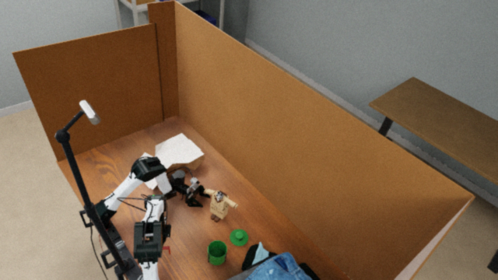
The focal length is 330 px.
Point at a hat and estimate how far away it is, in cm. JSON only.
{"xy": [240, 234], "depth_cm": 163.9}
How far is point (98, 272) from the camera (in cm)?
217.5
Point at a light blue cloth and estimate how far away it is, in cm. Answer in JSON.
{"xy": [261, 251], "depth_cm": 158.5}
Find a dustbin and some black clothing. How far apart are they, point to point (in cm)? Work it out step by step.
Dustbin: at (219, 257), depth ≈ 148.8 cm
Black clothing: at (251, 251), depth ≈ 158.7 cm
Gap in the image plane ≈ 14.9 cm
Depth gap = 158.7 - 148.8 = 9.9 cm
Total distance = sqrt(gap in the image plane^2 + depth gap^2) = sqrt(14.9^2 + 9.9^2) = 17.9 cm
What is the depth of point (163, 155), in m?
1.882
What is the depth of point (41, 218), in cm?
240.6
